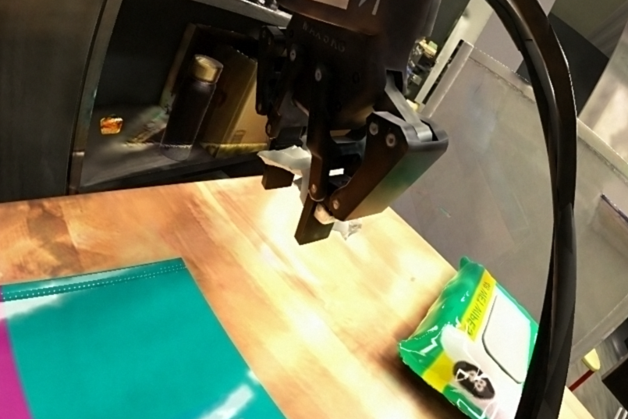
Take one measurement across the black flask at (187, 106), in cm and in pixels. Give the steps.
Real size ≈ 6.8 cm
Endpoints: (174, 102), (204, 113)
Apparent size = √((204 - 174)² + (113 - 102)²) = 32 px
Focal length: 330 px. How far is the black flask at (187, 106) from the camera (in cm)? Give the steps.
Depth = focal length · real size / apparent size = 330 · 6.8 / 32 = 70.1 cm
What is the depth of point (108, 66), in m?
0.71
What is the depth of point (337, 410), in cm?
16.7
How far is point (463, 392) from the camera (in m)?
0.18
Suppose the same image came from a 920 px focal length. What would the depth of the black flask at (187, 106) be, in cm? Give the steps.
Depth = focal length · real size / apparent size = 920 · 6.8 / 32 = 195.5 cm
